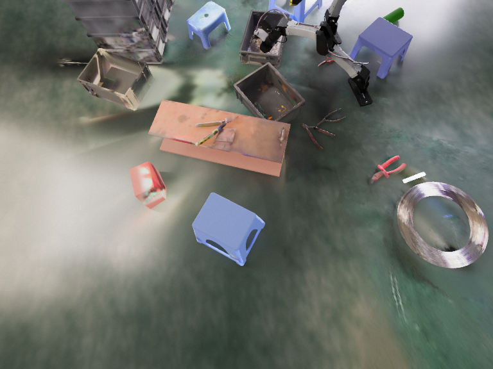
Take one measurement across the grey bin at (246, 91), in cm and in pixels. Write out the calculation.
Actual size ≈ 34.9 cm
Edges: (248, 75), (290, 120)
Apparent size = √((290 - 248)² + (120 - 75)²) = 62 px
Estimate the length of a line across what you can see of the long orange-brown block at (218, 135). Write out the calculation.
Actual size ≈ 69.3 cm
Edges: (153, 121), (284, 150)
Apparent size = √((284 - 153)² + (150 - 121)²) = 134 px
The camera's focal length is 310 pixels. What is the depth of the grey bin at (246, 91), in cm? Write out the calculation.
Depth = focal length · actual size / apparent size = 310 · 34.9 / 62 = 174.5 cm
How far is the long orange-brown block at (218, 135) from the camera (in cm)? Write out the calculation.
Depth = focal length · actual size / apparent size = 310 · 69.3 / 134 = 160.3 cm
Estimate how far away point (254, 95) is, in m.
1.800
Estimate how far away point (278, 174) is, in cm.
161.1
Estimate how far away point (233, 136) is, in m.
1.499
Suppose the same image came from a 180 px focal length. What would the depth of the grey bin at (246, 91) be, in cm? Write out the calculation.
Depth = focal length · actual size / apparent size = 180 · 34.9 / 62 = 101.3 cm
